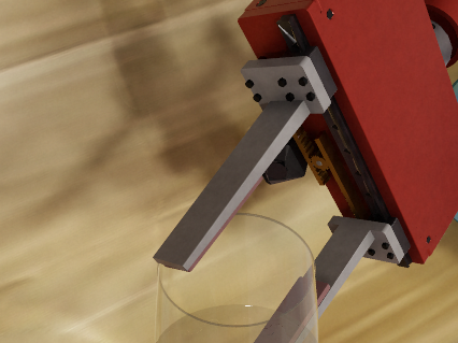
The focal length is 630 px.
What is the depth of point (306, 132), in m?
0.323
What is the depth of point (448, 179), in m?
0.354
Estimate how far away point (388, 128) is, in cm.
30.8
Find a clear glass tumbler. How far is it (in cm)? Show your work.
Location: (260, 333)
Edges: (155, 341), (318, 341)
Apparent size = 318 − 155 = 163 px
True size ≈ 6.4 cm
Depth = focal length × true size / apparent size = 630 × 6.4 / 163 = 24.7 cm
